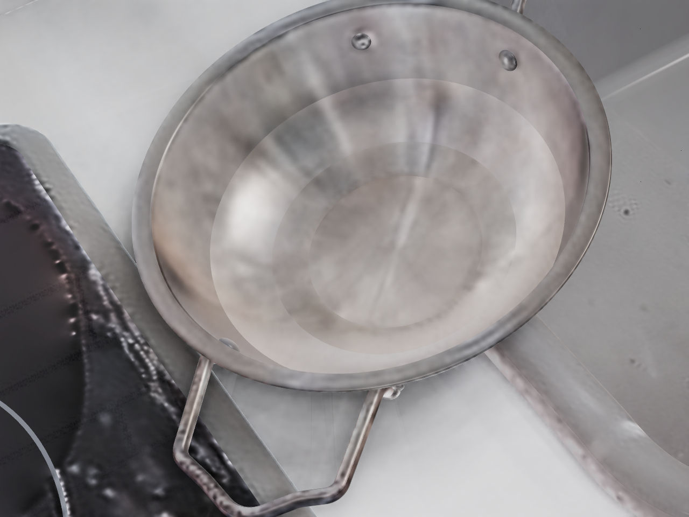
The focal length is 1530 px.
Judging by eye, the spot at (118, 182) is 14.0 in from the camera.
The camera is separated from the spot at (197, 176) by 13.1 in.
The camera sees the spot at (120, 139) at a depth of 14.4 in.
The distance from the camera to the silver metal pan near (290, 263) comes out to 13.2 in.
